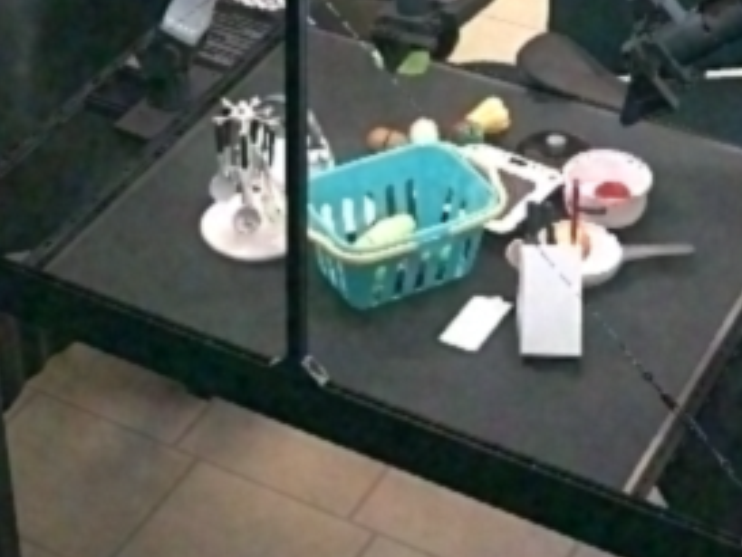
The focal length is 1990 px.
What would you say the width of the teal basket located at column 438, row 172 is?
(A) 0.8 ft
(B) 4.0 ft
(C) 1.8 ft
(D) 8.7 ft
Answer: (A) 0.8 ft
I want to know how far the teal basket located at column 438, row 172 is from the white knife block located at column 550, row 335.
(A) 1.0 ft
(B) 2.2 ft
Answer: (A) 1.0 ft
